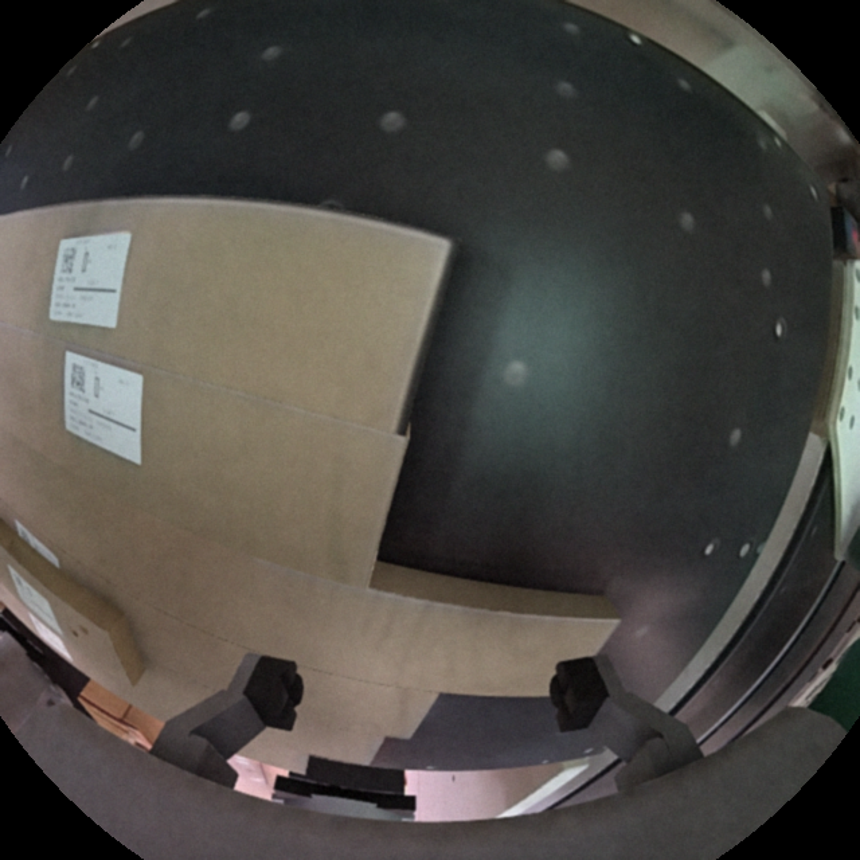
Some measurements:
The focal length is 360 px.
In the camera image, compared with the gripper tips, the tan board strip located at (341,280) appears higher.
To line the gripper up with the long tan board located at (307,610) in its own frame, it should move 2.2 inches to the left and 0.9 inches down.
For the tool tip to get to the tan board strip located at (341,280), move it 1.1 inches to the left, 4.4 inches up and 2.0 inches forward.
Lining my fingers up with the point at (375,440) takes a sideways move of 0.7 inches to the left.
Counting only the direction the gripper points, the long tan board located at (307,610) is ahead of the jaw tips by 2.0 inches.
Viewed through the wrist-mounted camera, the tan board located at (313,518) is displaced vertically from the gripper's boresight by 1.0 inches up.
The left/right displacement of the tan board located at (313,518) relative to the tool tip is 1.7 inches to the left.
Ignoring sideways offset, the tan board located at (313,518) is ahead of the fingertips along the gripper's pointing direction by 2.0 inches.
